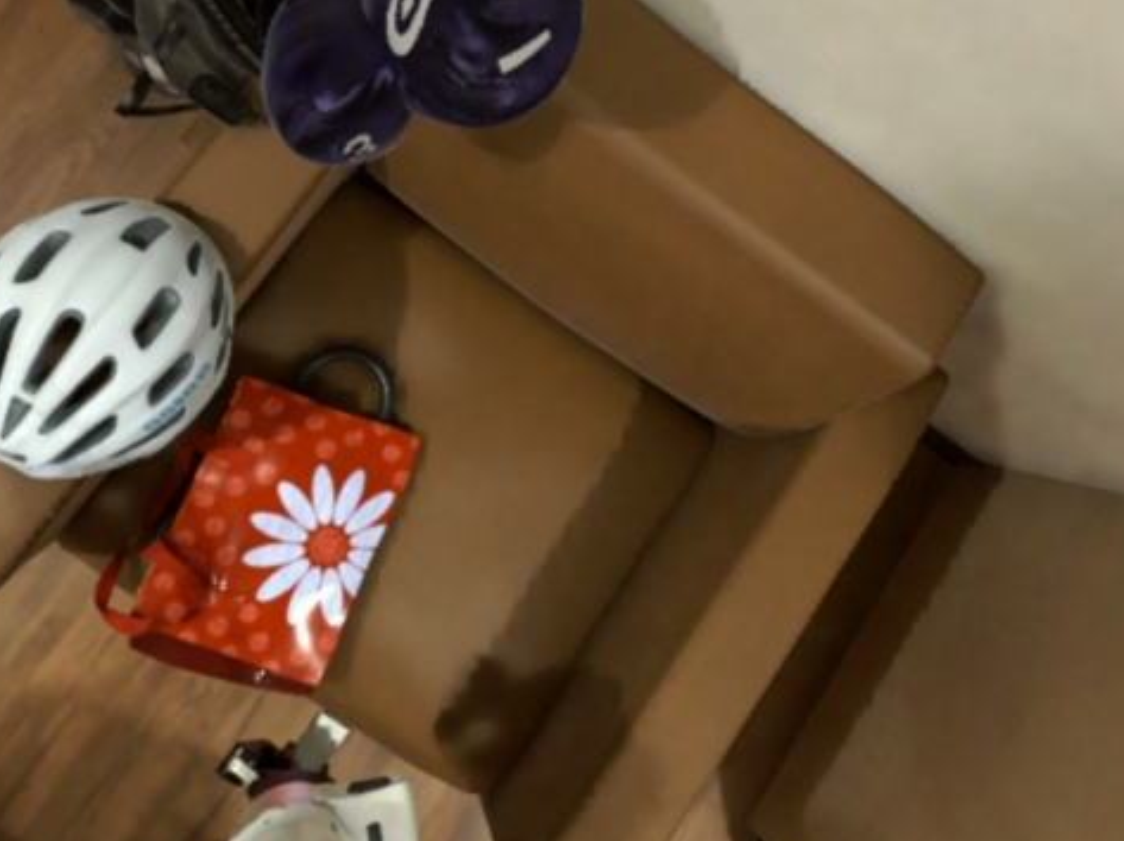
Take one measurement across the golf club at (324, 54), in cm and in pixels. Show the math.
True size ≈ 8.5 cm
Edges: (261, 77), (378, 35)
Size in pixels = √((378 - 261)² + (77 - 35)²) = 124 px
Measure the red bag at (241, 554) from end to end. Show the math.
True size ≈ 29.5 cm
Edges: (191, 671), (309, 399)
Size in pixels = √((309 - 191)² + (671 - 399)²) = 296 px
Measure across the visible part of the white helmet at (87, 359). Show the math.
True size ≈ 22.9 cm
Edges: (87, 199), (87, 474)
Size in pixels = 474 - 199 = 275 px
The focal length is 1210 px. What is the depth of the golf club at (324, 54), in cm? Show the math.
Depth = focal length × true size / size in pixels = 1210 × 8.5 / 124 = 82.9 cm
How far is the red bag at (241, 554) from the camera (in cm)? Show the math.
Depth = focal length × true size / size in pixels = 1210 × 29.5 / 296 = 120.6 cm
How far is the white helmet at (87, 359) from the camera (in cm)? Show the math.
Depth = focal length × true size / size in pixels = 1210 × 22.9 / 275 = 100.8 cm
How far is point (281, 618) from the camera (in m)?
1.260
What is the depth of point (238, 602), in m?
1.251
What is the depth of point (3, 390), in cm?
95.0
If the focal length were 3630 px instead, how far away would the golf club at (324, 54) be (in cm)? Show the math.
Depth = focal length × true size / size in pixels = 3630 × 8.5 / 124 = 248.8 cm
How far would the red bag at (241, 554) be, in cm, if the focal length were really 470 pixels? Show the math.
Depth = focal length × true size / size in pixels = 470 × 29.5 / 296 = 46.8 cm
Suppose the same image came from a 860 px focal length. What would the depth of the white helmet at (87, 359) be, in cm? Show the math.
Depth = focal length × true size / size in pixels = 860 × 22.9 / 275 = 71.6 cm
